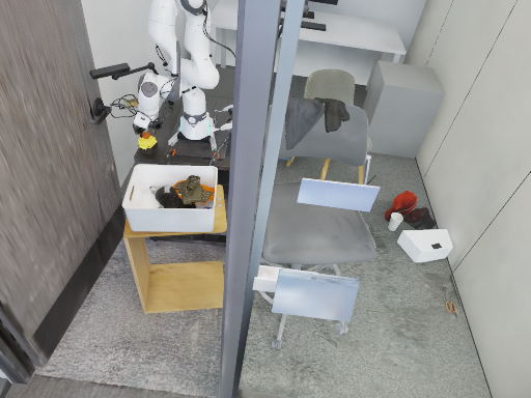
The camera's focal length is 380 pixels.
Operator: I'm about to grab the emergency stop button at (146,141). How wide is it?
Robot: 10 cm
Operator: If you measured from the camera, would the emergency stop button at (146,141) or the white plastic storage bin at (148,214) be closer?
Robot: the white plastic storage bin
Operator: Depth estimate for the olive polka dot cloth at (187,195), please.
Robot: 173 cm
